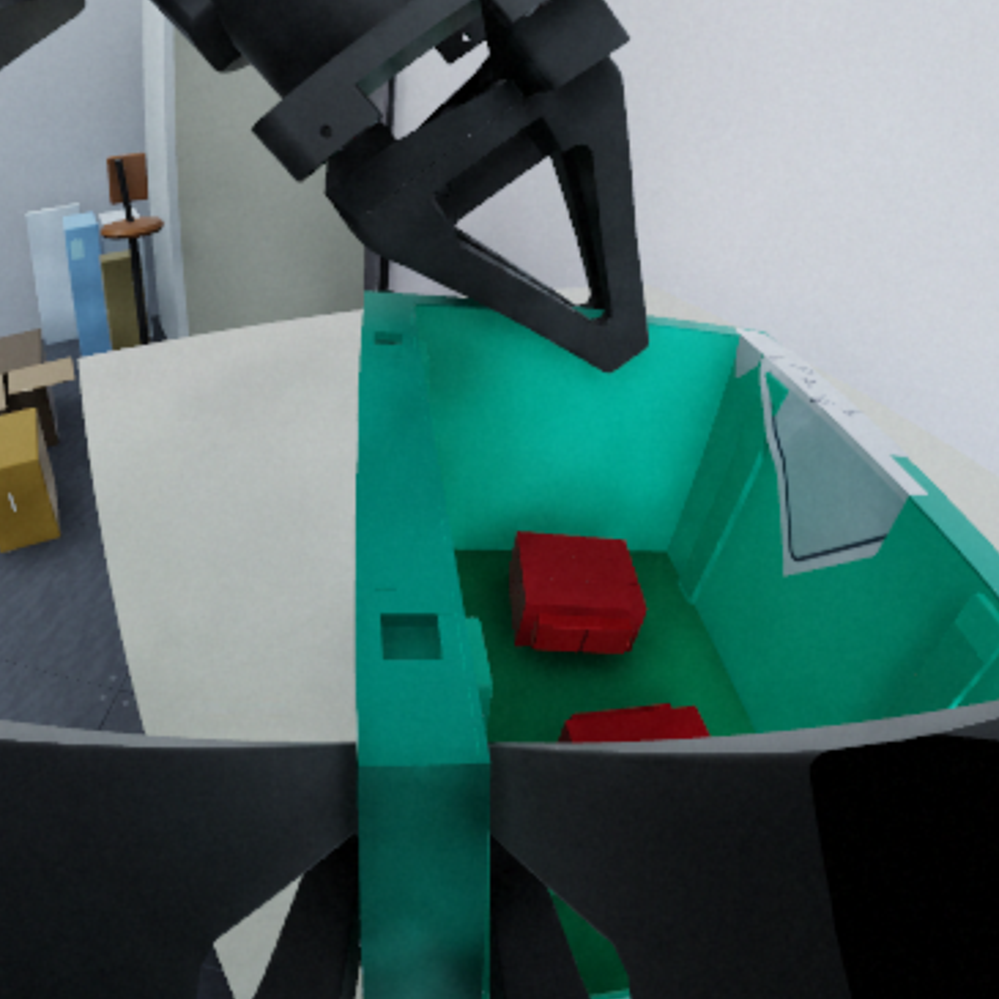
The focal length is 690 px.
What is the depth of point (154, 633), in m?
0.332
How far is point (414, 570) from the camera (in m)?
0.084
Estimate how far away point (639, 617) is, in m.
0.166
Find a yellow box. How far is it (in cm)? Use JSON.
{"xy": [31, 483], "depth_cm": 145.4}
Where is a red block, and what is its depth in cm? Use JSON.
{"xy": [600, 587], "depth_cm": 17.0}
